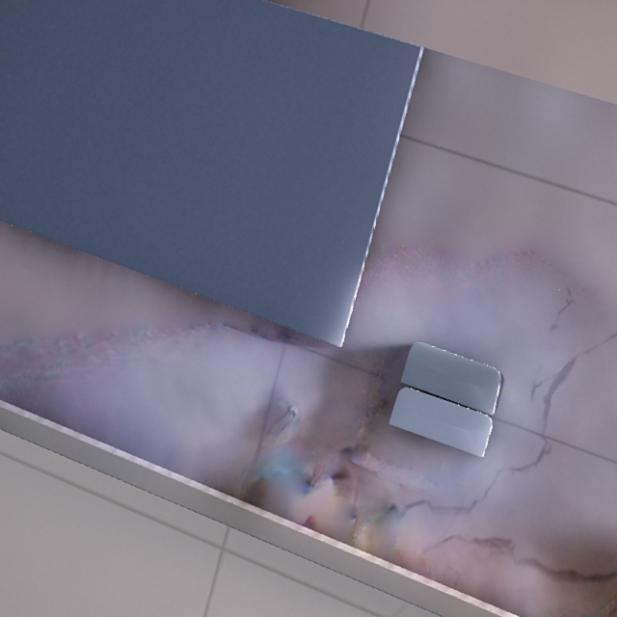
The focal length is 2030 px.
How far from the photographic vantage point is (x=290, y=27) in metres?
3.50

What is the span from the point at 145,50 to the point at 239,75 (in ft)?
0.65

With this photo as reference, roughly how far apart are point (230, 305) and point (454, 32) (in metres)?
0.63

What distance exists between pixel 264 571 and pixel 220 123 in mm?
794

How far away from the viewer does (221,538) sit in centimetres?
363.1

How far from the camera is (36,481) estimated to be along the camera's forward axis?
380.2 cm

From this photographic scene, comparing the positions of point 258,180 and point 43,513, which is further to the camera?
point 43,513

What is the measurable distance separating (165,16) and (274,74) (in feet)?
0.80

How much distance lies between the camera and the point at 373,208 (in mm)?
3455

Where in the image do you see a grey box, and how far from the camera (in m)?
(462, 375), 3.399 m

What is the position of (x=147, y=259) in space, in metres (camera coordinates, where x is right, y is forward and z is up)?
(-0.289, 3.663, 0.088)

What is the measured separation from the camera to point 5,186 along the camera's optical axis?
3.79m

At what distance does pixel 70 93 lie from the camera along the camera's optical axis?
12.180 ft

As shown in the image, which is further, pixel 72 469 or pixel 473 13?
pixel 72 469

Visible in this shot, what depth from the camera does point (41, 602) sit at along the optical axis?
381.4 centimetres

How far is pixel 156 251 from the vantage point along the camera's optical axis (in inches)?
143.84

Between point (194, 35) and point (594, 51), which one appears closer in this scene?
point (594, 51)

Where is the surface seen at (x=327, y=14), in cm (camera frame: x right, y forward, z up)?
(3.2, 347.2, 50.1)
